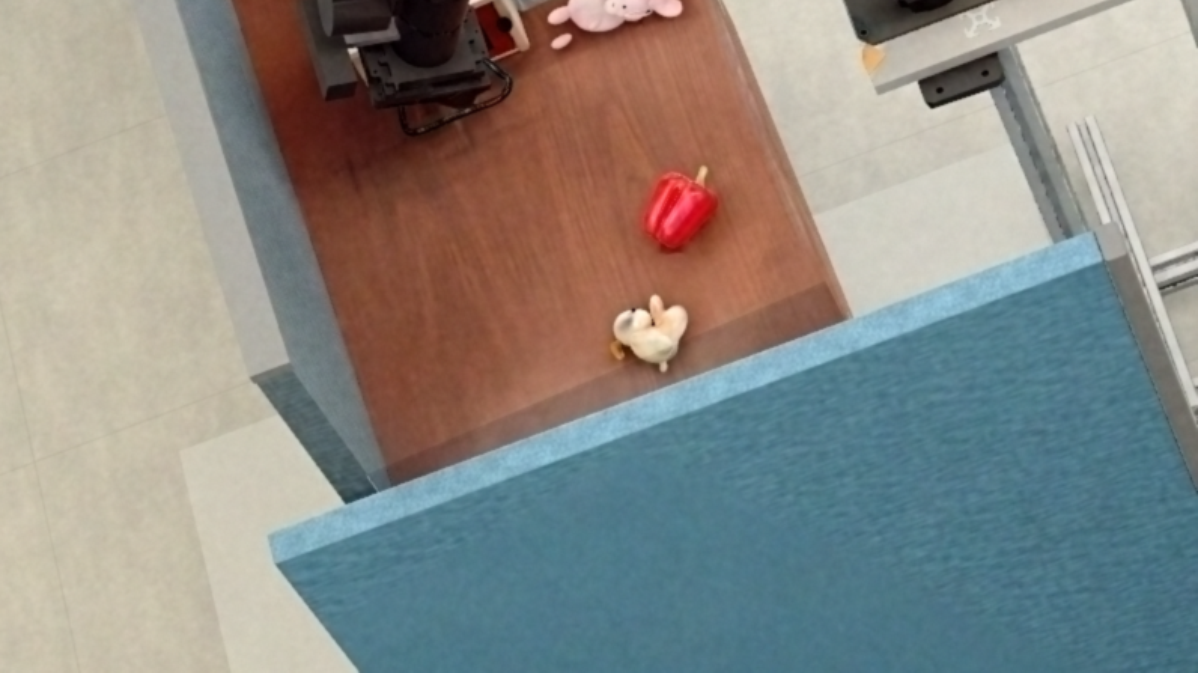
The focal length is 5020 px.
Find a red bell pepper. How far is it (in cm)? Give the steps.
Pixel: (681, 216)
Opposite edges: (648, 236), (705, 175)
Size in pixels = √((705 - 648)² + (236 - 175)²) = 83 px
True size ≈ 7.0 cm
Distance = focal length · true size / size in pixels = 5020 · 7.0 / 83 = 423.4 cm
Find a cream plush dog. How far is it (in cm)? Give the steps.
Pixel: (638, 327)
Opposite edges: (611, 346), (684, 309)
Size in pixels = √((684 - 611)² + (346 - 309)²) = 82 px
True size ≈ 6.7 cm
Distance = focal length · true size / size in pixels = 5020 · 6.7 / 82 = 410.2 cm
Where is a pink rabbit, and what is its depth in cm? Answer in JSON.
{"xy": [601, 17], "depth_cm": 427.9}
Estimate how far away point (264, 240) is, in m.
4.020
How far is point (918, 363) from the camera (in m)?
3.978
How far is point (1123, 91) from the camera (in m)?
4.978
